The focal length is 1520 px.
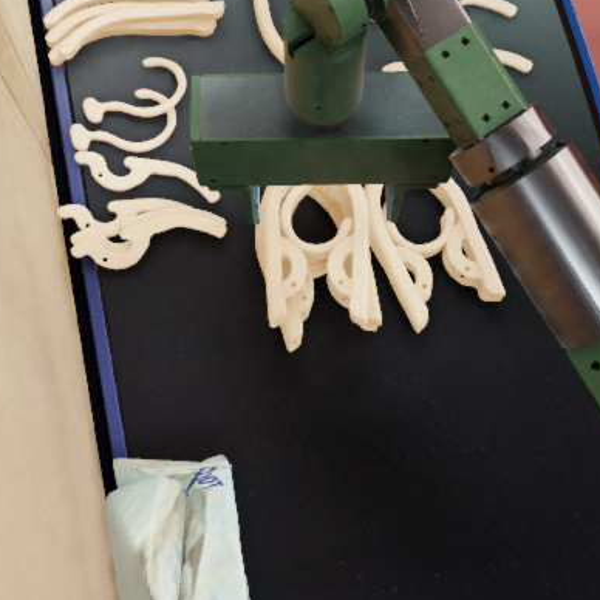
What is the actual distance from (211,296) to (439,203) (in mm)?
181

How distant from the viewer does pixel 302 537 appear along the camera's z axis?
3.417ft

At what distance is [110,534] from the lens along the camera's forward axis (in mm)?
1037

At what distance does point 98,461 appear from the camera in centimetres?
106.4

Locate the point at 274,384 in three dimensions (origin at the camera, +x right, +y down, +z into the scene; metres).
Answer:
(-0.018, 0.059, 1.073)

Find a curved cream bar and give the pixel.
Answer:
[67, 47]

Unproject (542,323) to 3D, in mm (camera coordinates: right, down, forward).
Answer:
(172, 17, 1084)

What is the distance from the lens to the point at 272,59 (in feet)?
3.765

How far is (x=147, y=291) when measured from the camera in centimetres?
109.4

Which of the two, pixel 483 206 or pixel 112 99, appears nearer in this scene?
pixel 483 206

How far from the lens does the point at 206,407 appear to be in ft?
3.505

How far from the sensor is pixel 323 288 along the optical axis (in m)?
1.093

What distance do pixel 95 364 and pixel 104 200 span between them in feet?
0.397

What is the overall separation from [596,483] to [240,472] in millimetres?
243

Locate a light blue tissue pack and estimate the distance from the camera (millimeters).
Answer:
(155, 557), 976 millimeters

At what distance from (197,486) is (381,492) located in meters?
0.130

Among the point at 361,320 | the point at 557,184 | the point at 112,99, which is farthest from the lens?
the point at 112,99

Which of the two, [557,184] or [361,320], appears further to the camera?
[361,320]

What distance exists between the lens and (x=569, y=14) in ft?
3.802
